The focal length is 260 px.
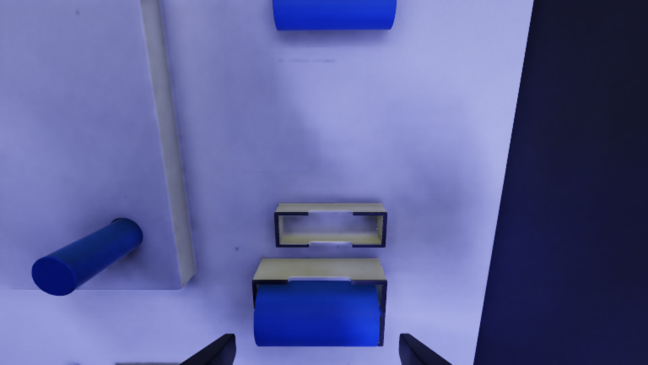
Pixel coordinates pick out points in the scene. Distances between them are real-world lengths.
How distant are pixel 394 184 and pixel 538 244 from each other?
3.69 inches

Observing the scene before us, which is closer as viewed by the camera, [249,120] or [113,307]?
[249,120]

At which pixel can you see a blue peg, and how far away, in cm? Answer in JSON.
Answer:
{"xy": [65, 269], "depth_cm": 9.4}

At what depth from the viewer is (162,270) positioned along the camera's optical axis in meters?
0.134

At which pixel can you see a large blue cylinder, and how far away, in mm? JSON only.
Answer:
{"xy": [330, 308], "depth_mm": 122}

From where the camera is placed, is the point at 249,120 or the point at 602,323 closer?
the point at 249,120

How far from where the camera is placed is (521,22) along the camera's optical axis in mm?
119

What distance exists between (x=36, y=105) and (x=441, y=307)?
0.738ft

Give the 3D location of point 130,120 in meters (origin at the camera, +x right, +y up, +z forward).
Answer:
(-0.085, 0.027, 0.116)

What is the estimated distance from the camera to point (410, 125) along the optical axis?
13.0 cm

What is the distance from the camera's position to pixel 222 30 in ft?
0.395

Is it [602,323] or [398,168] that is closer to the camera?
[398,168]

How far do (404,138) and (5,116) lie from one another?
0.181 meters

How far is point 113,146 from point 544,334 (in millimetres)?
263

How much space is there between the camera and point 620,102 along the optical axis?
0.434ft

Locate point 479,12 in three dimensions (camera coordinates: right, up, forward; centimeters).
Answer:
(6.9, 7.6, 11.8)

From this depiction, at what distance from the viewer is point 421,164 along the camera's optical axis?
0.442 ft

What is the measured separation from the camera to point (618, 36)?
4.93 inches

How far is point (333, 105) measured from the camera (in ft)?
0.420
